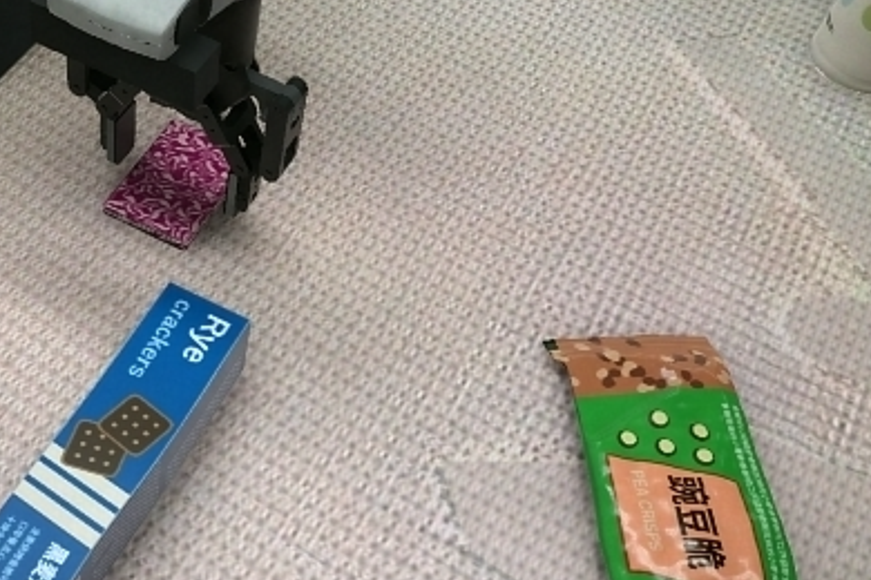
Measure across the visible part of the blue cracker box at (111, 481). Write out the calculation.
True size: about 6.2 cm
Edge pixels: (51, 442), (151, 508)
Size in the image = sqrt((151 - 51)^2 + (508 - 442)^2) = 120 px
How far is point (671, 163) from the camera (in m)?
0.919
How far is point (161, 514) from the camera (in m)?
0.716
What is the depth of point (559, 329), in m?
0.823
